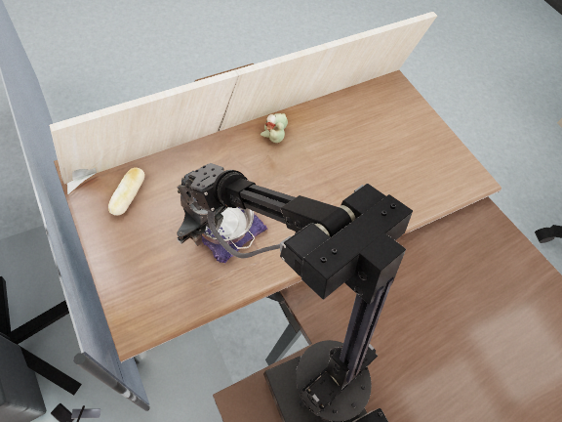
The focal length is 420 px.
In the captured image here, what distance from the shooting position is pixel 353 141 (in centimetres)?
90.5

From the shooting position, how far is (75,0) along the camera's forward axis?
206.5 centimetres

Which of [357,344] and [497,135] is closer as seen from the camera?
[357,344]

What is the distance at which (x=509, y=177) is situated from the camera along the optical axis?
191.0 centimetres

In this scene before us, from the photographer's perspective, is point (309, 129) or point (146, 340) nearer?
point (146, 340)

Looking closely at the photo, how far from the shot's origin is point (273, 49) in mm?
2099

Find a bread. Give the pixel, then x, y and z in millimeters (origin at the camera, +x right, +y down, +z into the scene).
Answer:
(127,192), at (-274, -32, 734)

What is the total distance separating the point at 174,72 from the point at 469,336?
1.67m

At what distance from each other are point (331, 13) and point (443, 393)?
6.936 feet

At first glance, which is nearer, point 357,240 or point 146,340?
point 357,240

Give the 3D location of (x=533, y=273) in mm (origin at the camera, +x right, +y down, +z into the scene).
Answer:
(480, 118, 836)

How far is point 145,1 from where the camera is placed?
2.14m

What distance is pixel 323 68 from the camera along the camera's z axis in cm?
87.6

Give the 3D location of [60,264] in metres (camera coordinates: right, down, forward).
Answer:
(-0.335, 0.080, 0.618)

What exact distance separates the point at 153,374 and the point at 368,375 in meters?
0.91

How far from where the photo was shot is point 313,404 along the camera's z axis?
1.718 ft

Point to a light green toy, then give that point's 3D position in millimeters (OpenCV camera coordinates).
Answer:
[275, 126], at (-12, -171, 856)

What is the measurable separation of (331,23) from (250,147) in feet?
5.53

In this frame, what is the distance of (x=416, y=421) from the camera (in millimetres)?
667
